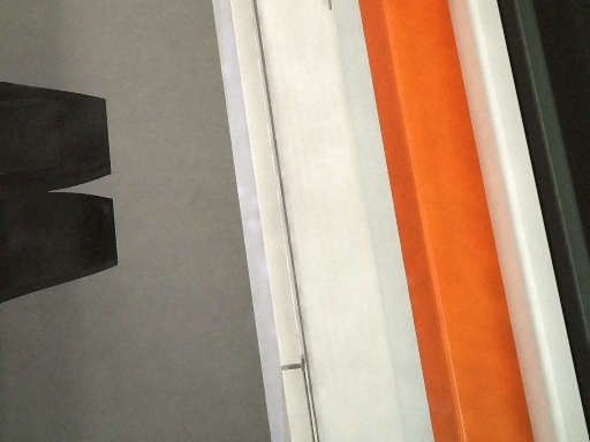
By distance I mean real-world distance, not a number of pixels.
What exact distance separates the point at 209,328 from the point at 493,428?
102.4 cm

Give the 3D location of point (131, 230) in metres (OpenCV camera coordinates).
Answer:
(-0.147, 0.009, 1.574)

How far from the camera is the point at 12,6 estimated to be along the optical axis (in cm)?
167.1

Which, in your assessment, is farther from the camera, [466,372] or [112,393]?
[112,393]

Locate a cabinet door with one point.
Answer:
(296,387)

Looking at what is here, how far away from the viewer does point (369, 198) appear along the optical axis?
0.631 m

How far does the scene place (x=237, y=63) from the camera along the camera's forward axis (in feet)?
3.167

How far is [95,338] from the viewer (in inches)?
60.29

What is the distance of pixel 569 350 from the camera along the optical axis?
491 mm

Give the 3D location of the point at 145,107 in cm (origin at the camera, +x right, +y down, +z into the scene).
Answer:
(-13.9, -10.5, 162.5)

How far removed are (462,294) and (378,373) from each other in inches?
3.08

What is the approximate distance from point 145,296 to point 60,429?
5.54 inches

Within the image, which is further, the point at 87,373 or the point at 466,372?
the point at 87,373

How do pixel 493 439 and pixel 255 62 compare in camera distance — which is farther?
pixel 255 62

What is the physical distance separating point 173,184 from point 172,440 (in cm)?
24.2

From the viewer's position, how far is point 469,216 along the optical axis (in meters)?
0.549

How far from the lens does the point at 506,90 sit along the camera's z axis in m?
0.525

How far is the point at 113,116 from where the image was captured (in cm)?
162.1
